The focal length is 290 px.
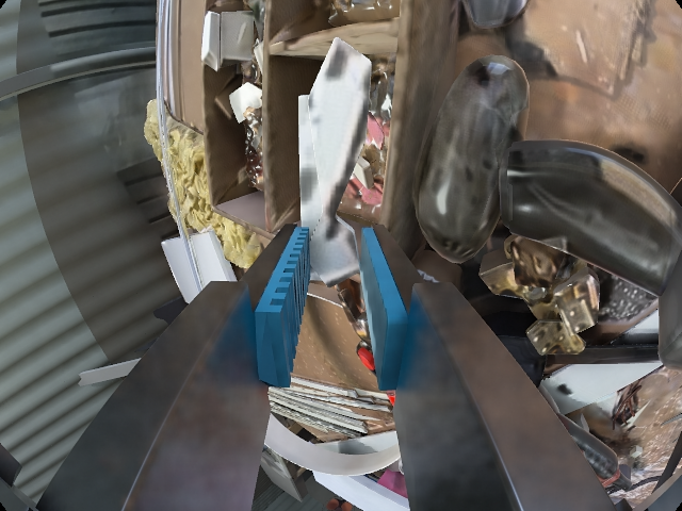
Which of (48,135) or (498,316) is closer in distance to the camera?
(498,316)

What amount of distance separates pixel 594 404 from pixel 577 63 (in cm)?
28.8

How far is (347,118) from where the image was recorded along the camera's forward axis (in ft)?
0.232

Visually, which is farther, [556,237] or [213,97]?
[213,97]

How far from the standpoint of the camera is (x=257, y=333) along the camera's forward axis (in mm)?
41

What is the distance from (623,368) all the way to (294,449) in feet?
1.281

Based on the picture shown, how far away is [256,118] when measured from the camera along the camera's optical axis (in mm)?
253

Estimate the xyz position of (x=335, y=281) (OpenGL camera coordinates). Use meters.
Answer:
(-0.002, -0.008, -0.090)

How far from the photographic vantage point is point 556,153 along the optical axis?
97mm

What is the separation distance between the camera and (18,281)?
51.4cm

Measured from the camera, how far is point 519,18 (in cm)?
11.8

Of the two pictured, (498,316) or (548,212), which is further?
(498,316)

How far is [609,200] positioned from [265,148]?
214 mm

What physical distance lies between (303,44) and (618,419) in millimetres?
421

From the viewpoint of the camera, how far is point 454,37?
0.146m

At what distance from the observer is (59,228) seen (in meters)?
0.607

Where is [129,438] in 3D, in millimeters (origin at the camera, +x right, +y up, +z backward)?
(-15, -13, -14)
